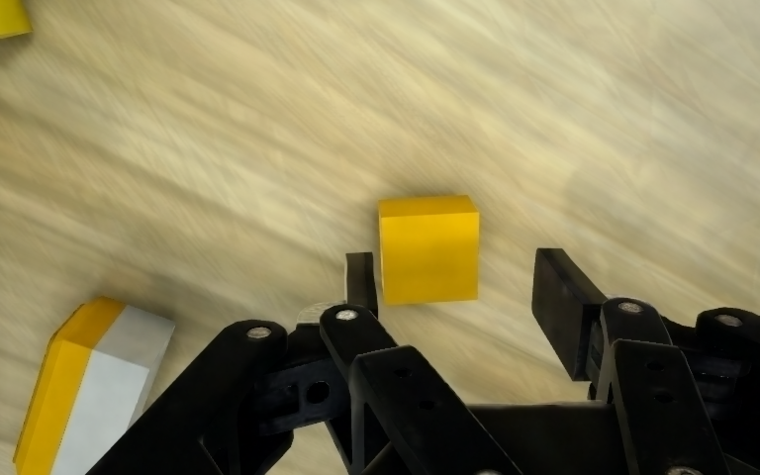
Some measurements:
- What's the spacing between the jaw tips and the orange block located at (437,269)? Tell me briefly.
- Close to 0.8 inches.
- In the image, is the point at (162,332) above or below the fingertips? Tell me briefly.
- In the image, the point at (162,332) is below the fingertips.
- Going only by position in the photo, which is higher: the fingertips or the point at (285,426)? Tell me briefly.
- In the photo, the fingertips appear higher than the point at (285,426).
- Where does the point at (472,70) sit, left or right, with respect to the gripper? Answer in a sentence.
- Pretty sure it's right.
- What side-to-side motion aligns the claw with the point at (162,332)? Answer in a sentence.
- It comes to 3.9 inches left.
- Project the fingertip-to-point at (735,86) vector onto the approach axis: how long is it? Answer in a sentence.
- It's 1.7 inches.
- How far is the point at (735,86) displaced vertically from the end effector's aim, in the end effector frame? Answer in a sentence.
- That's 2.0 inches up, gripper frame.
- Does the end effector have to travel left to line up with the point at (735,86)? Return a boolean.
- False
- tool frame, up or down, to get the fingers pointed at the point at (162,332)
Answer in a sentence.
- Shift down.
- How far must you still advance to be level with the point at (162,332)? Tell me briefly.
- 1.4 inches.
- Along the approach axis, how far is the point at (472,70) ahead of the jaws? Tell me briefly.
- Something like 1.7 inches.
